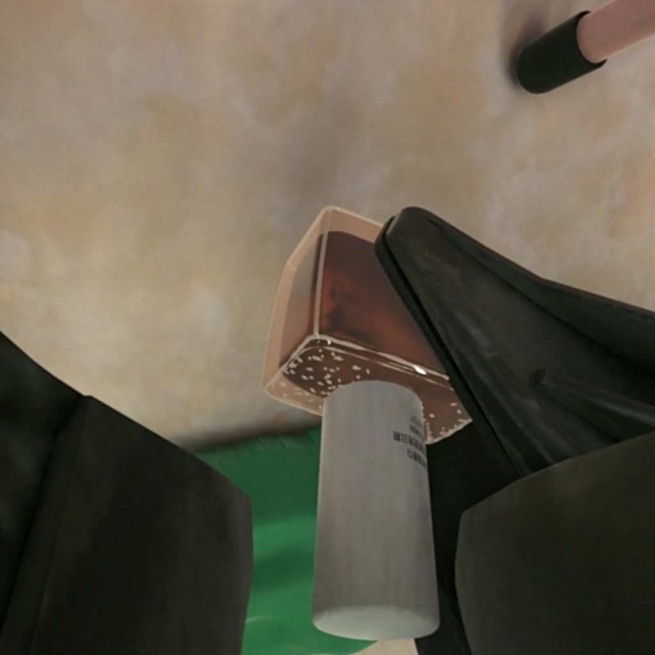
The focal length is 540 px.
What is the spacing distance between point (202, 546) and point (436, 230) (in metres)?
0.064

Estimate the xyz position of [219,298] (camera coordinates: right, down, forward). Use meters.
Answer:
(-0.039, -0.010, 0.192)

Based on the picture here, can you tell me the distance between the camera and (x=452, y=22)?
188 mm

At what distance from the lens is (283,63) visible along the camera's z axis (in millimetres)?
173

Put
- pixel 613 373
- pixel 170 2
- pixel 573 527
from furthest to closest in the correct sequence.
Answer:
pixel 170 2, pixel 613 373, pixel 573 527

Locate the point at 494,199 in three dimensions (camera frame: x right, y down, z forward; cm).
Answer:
(6.7, -5.2, 21.7)

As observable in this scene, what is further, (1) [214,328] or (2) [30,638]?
(1) [214,328]

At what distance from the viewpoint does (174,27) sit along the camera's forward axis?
0.160m

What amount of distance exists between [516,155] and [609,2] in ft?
0.193

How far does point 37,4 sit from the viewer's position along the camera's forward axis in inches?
5.81

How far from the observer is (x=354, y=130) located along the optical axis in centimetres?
18.8

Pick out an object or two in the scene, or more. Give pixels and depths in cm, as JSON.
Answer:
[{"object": "white nail polish cap", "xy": [389, 524], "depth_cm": 6.5}, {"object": "pink music stand", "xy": [538, 60], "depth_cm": 18.5}]

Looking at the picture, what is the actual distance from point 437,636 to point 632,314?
6.4 cm

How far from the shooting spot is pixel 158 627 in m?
0.037

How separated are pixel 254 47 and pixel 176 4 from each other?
25 millimetres

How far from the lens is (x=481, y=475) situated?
10.6 cm

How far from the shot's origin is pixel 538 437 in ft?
0.233

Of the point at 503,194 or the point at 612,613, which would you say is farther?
the point at 503,194
